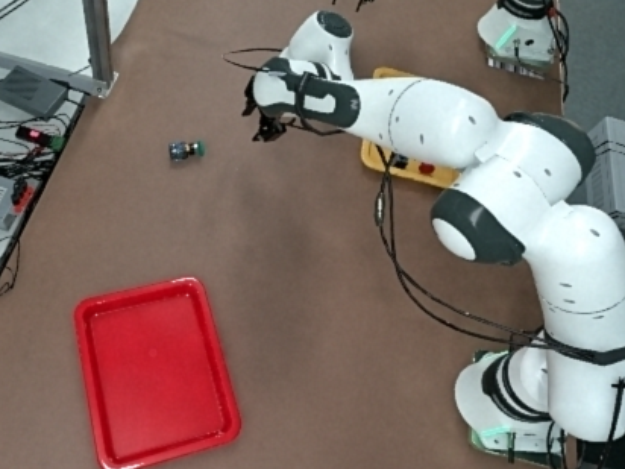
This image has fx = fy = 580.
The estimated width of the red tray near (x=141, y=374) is 26.3 cm.
